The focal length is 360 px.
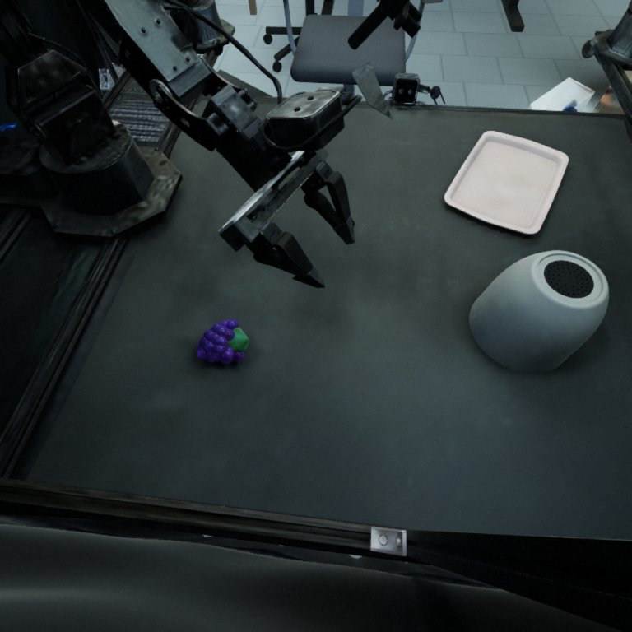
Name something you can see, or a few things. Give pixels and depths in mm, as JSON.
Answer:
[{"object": "pale pink rectangular tray", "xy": [509, 200], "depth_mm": 581}, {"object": "grey rounded container", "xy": [561, 302], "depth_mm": 357}]

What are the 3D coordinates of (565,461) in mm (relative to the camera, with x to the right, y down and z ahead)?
(267, 155, 388)

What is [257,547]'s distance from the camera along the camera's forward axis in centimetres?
61.3

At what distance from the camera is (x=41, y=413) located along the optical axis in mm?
419

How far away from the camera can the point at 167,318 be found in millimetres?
484

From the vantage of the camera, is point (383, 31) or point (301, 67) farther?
point (383, 31)

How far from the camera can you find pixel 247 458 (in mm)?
394

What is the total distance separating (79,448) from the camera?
402 mm

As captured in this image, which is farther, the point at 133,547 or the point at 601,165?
the point at 601,165

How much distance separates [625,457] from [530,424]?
98mm

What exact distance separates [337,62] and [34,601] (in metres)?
1.714

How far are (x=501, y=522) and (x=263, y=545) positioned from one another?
1.554ft

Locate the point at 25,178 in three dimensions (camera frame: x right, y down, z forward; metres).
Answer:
(-0.422, -0.199, 0.527)

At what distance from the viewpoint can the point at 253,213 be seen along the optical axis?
0.329 metres

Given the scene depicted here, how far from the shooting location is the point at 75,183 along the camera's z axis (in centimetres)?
49.5

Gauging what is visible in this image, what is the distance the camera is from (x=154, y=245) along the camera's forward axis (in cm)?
54.8

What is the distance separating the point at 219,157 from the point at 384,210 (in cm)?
31.3
